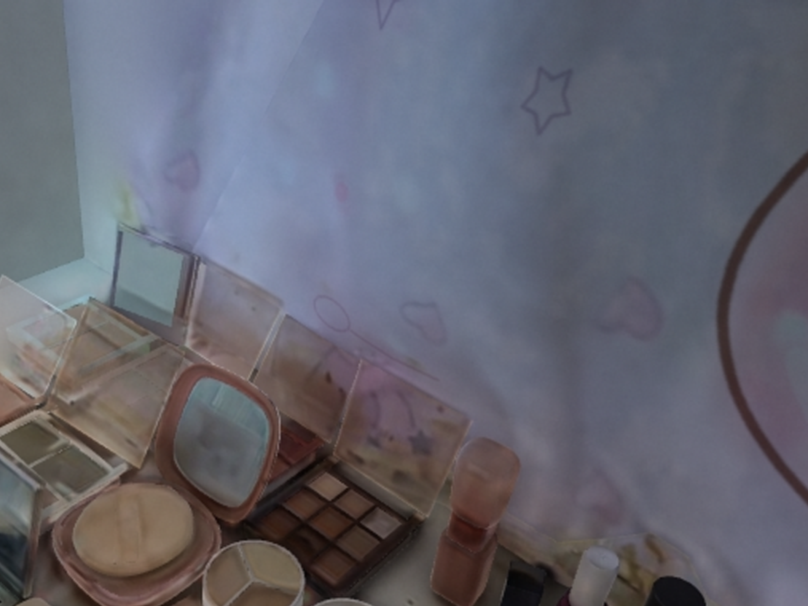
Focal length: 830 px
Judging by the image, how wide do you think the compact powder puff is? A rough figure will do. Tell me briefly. roughly 6 cm
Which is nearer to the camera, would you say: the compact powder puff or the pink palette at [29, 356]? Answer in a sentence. Pretty sure it's the compact powder puff.
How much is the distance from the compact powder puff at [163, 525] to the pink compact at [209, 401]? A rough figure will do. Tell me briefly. Roughly 7 cm.
